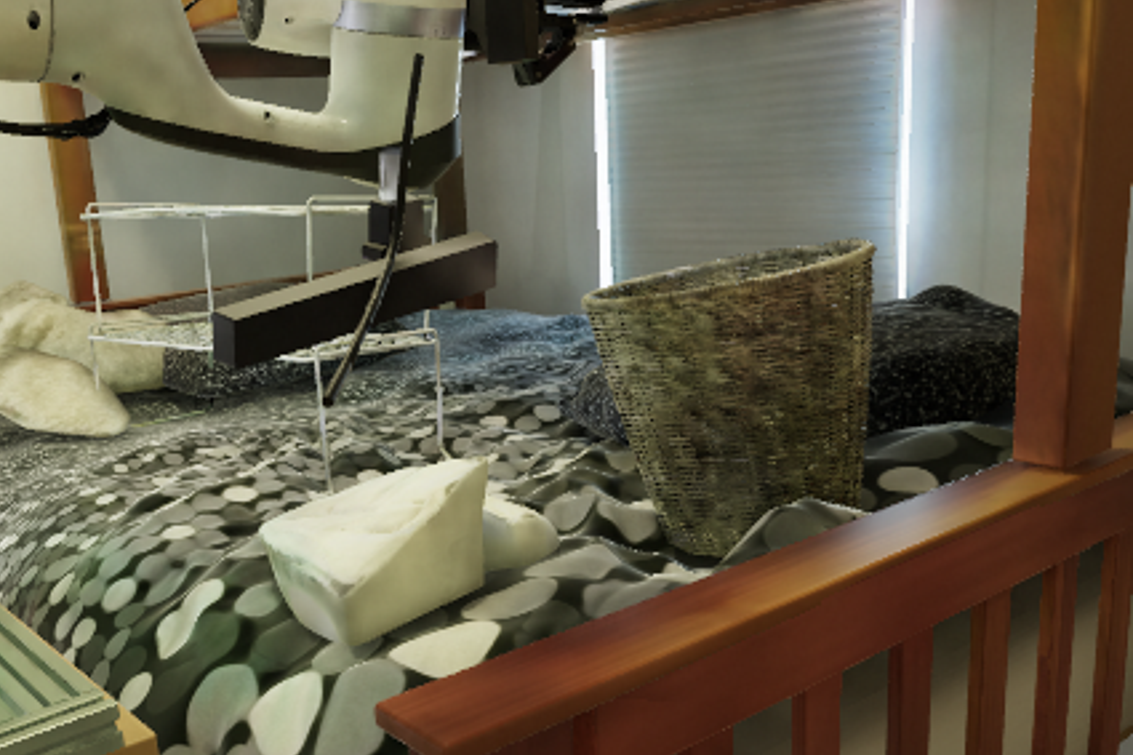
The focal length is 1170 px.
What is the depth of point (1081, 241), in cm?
82.9
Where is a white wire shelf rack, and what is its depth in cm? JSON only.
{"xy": [206, 329], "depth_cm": 191.9}
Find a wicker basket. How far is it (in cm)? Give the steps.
Location: (737, 302)
Opposite edges: (626, 431), (871, 369)
Apparent size = √((871 − 626)² + (431 − 369)²) = 253 px
Real size ≈ 23.5 cm
Depth = focal length × real size ÷ apparent size = 1170 × 23.5 ÷ 253 = 108.7 cm
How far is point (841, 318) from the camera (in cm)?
105.2
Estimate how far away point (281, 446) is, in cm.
171.8
